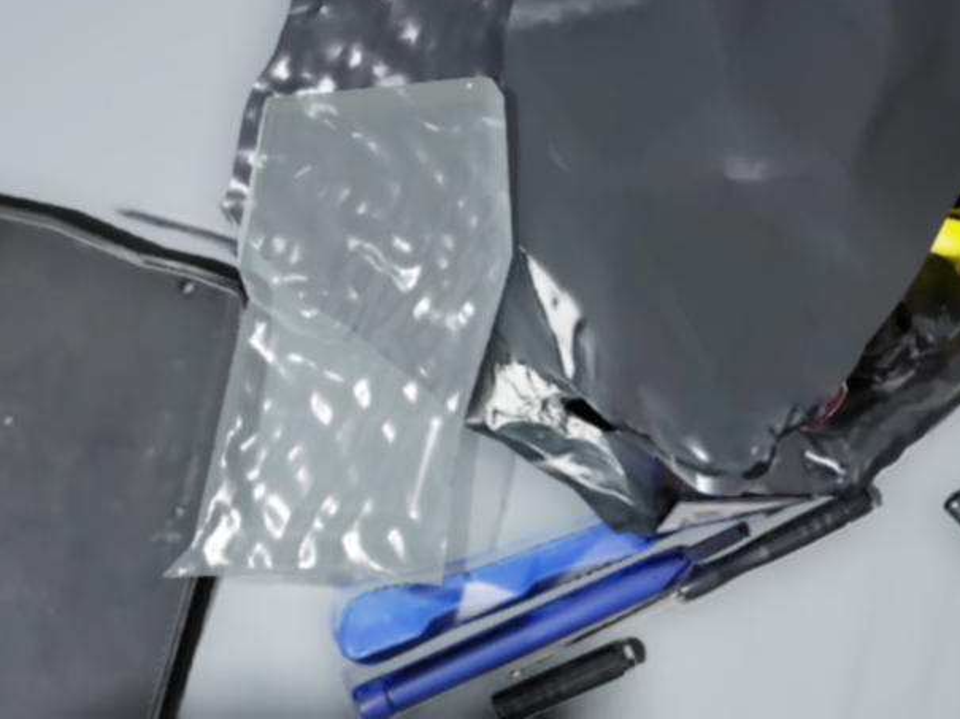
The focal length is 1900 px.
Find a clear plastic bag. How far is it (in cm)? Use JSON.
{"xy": [372, 307], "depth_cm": 37.9}
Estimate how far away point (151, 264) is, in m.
0.39
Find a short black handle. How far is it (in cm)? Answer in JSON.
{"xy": [619, 659], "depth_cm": 38.8}
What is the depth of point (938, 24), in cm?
40.0
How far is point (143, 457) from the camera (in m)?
0.39
